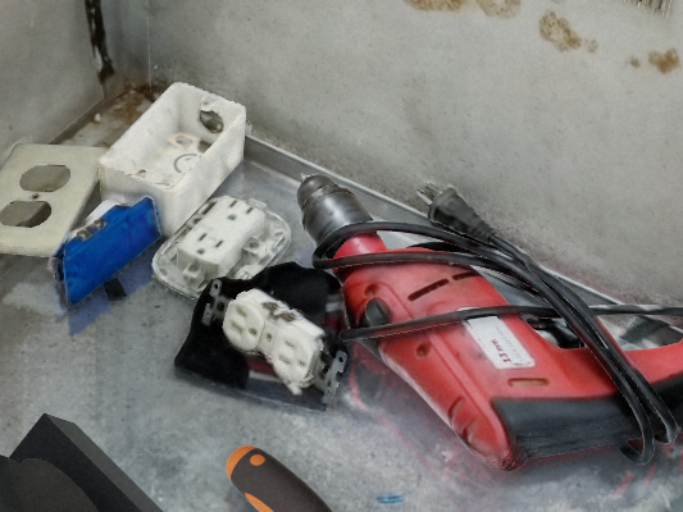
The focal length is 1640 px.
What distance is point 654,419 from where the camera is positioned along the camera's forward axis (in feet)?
3.294

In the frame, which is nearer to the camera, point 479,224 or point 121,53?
point 479,224

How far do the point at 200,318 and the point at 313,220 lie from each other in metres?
0.099

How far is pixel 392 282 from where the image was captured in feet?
3.403

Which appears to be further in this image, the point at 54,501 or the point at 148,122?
the point at 148,122

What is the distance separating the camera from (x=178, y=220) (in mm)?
1132

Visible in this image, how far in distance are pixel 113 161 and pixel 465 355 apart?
300mm

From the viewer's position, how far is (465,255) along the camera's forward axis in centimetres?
104.3

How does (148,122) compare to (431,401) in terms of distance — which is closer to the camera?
(431,401)

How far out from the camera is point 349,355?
105.2 cm

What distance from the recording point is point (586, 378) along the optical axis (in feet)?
3.287

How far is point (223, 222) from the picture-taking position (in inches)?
44.05

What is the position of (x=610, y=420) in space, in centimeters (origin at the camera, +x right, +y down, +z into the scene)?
(16.3, 10.0, 99.3)

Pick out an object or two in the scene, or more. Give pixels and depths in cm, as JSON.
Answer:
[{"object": "cream cover plate", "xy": [28, 156], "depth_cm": 115.5}, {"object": "white box", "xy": [169, 164], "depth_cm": 118.6}, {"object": "cream outlet", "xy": [250, 312], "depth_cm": 103.8}, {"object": "red drill", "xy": [419, 298], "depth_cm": 102.3}]

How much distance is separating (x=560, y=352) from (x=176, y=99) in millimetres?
358

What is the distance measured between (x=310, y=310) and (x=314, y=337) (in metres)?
0.040

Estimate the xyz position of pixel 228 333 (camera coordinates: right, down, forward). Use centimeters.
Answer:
(-7.2, 5.0, 105.2)

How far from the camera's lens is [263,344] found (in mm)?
1042
